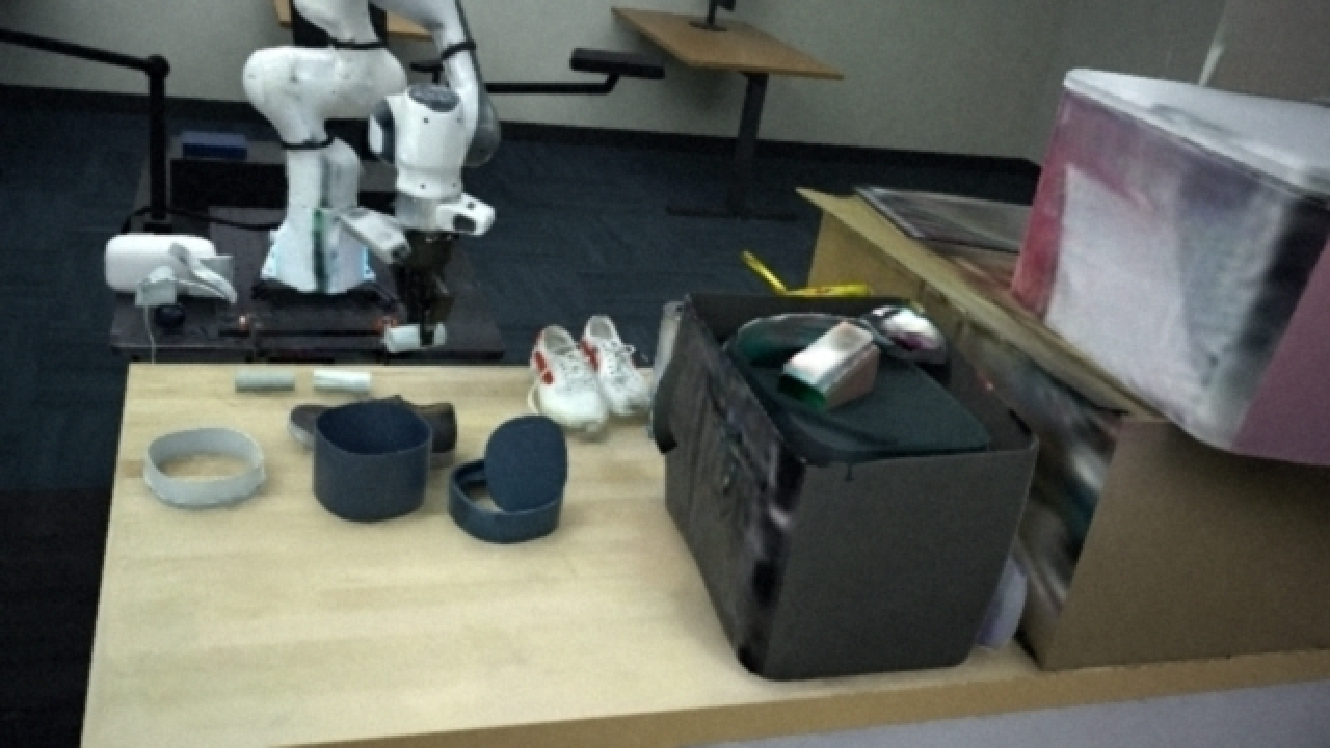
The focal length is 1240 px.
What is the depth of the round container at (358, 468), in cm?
146.4
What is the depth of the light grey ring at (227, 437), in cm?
143.8
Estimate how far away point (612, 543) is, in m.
1.53
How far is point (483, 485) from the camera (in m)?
1.60
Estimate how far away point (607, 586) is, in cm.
144.7
